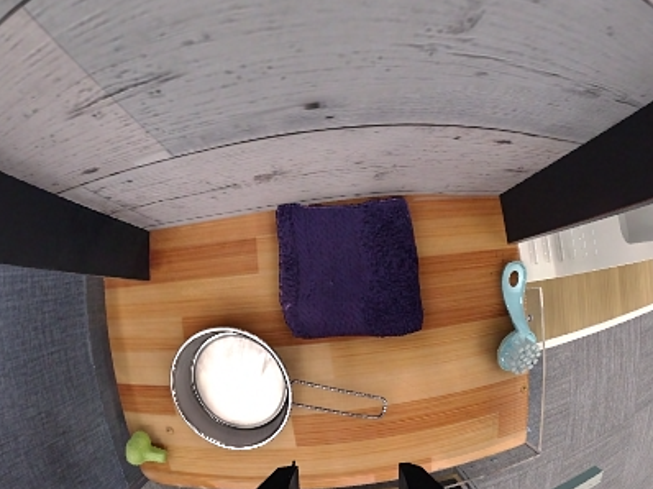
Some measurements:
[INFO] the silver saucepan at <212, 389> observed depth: 9.0 in
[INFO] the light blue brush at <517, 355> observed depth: 7.9 in
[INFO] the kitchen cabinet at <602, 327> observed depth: 13.4 in
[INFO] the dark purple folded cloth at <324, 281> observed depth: 9.2 in
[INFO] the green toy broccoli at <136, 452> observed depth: 7.7 in
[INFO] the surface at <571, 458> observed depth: 27.9 in
